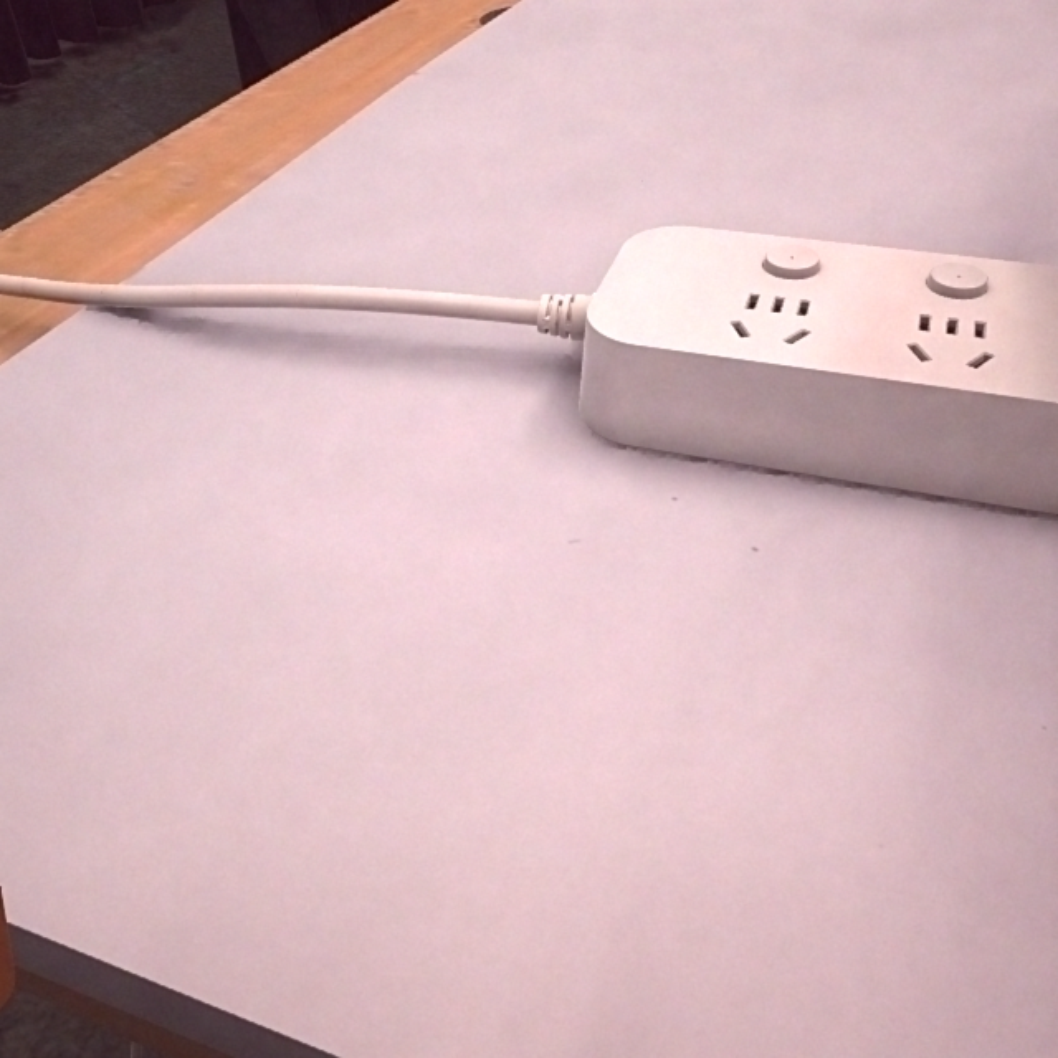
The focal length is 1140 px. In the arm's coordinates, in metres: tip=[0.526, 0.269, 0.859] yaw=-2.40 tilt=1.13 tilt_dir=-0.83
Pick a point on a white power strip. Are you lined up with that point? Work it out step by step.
White power strip: at (860, 341)
Going straight down, the gripper lands: below the picture
Gap right in the picture: about 0.073 m
Gap up in the picture: about 0.202 m
Picture right, in the arm's axes = (cos(yaw), sin(yaw)) = (cos(-2.40), sin(-2.40)) = (-0.737, -0.675)
Picture up, in the arm's axes = (-sin(yaw), cos(yaw)) = (0.675, -0.737)
Move = gap right * picture right + gap up * picture up = 0.073 * (-0.737, -0.675) + 0.202 * (0.675, -0.737) = (0.083, -0.198) m
Goal = tip + move = (0.526, 0.269) + (0.083, -0.198) = (0.609, 0.071) m
Length of the move = sqrt(0.083^2 + (-0.198)^2) = 0.215 m
Lined up (within 0.02 m)? 0.215 >= 0.02, so no
